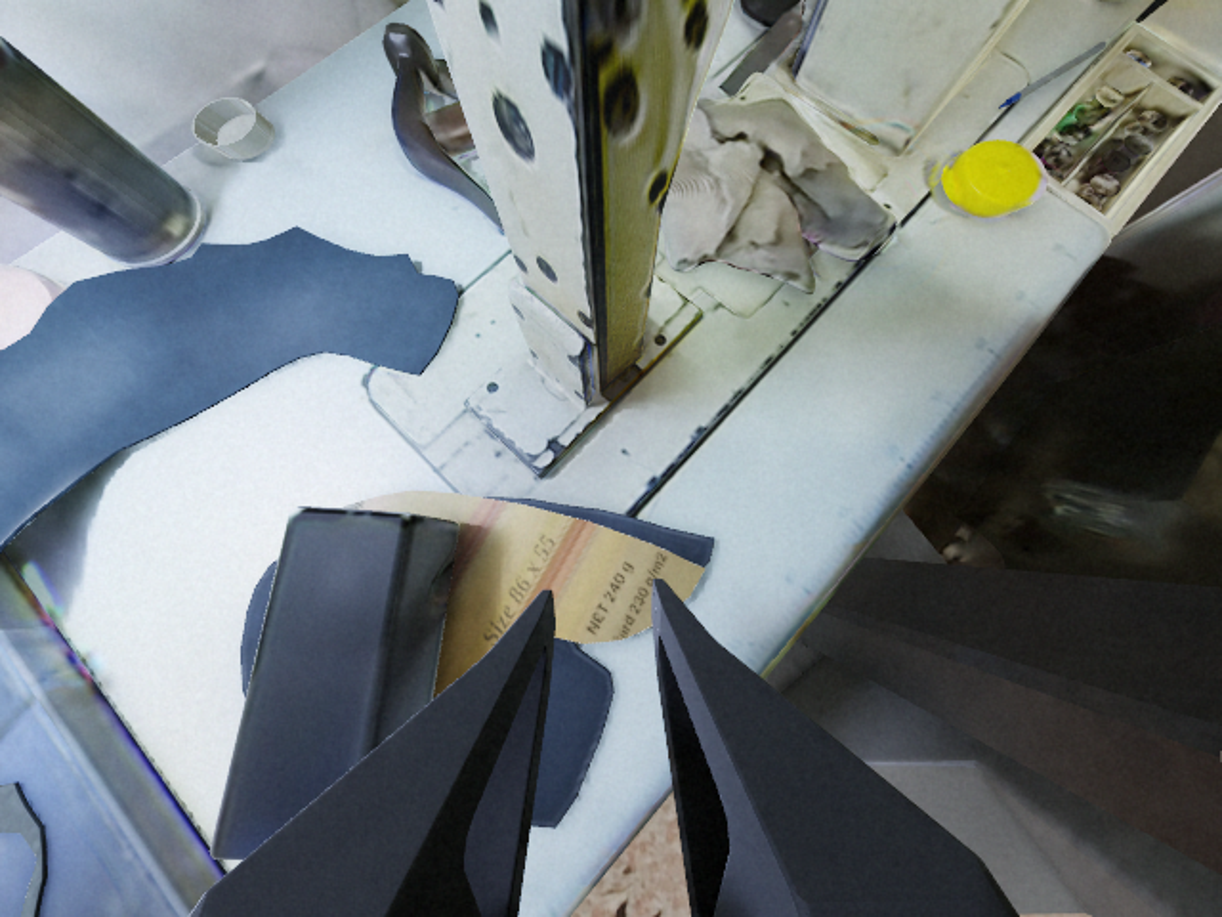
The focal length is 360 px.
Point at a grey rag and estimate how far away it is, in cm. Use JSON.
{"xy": [737, 205], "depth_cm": 21.7}
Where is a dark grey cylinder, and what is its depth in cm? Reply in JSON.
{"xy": [134, 207], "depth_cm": 21.4}
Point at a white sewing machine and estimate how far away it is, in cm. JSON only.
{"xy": [522, 404], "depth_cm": 21.0}
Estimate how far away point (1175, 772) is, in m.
0.193
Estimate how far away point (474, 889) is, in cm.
6.7
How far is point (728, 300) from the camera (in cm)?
23.3
